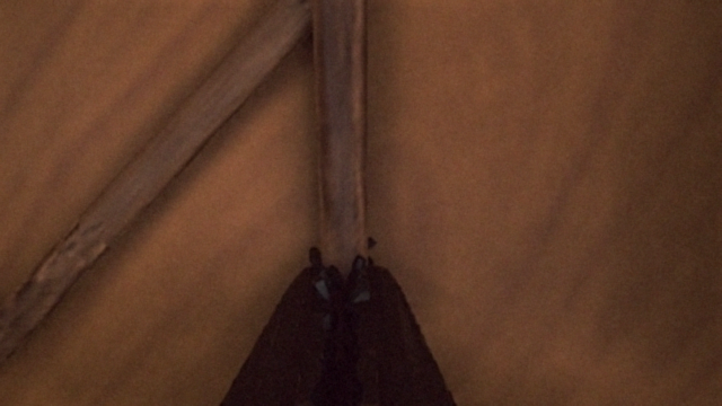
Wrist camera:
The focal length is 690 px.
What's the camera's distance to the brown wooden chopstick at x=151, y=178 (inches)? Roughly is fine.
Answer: around 3 inches
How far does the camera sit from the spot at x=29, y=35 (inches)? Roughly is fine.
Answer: around 3 inches
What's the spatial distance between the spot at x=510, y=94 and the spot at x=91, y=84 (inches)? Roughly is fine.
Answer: around 2 inches
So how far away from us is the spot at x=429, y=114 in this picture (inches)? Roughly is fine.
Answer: around 3 inches
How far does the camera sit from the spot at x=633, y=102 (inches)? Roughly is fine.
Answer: around 3 inches
